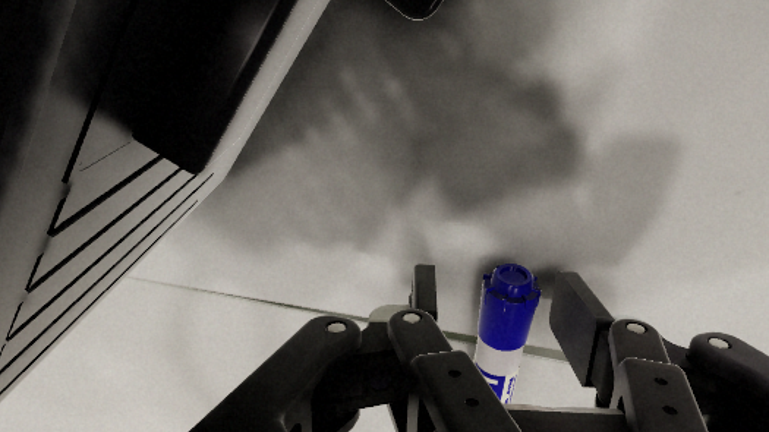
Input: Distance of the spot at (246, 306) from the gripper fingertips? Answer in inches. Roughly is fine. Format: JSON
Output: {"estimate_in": 4}
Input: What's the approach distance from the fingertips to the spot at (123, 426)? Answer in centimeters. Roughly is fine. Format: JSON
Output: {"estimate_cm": 4}
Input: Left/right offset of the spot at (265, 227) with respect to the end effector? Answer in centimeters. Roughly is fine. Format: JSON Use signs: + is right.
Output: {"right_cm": -8}
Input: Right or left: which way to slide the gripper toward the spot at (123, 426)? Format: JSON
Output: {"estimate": "left"}
